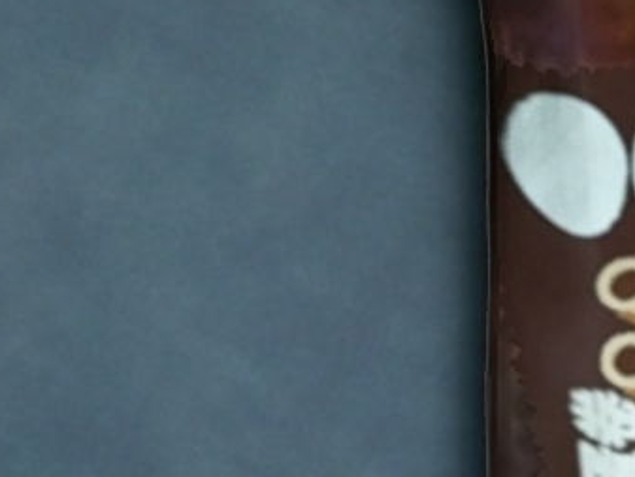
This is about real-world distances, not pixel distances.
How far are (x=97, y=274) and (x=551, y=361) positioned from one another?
7.7cm

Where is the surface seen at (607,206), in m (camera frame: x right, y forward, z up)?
(0.045, 0.225, 0.005)

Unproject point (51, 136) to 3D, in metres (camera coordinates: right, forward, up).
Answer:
(-0.045, 0.241, 0.017)

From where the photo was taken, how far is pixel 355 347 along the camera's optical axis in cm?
24.7

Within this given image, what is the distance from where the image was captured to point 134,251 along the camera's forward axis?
0.244 metres

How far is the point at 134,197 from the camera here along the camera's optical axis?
24.3 cm

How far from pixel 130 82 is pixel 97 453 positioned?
0.064 m

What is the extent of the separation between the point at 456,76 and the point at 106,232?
6.5cm

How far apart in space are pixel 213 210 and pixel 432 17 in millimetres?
49

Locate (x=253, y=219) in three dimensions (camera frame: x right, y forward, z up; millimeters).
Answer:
(-11, 244, 3)

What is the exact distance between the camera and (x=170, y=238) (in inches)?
9.59

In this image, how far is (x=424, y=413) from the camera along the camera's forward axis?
0.817 ft

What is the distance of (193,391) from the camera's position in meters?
0.247

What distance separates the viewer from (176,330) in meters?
0.246

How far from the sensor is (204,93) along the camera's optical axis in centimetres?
24.0

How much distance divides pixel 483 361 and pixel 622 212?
1.54 inches

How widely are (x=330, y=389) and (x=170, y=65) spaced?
6.2 centimetres

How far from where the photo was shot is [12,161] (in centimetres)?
24.1
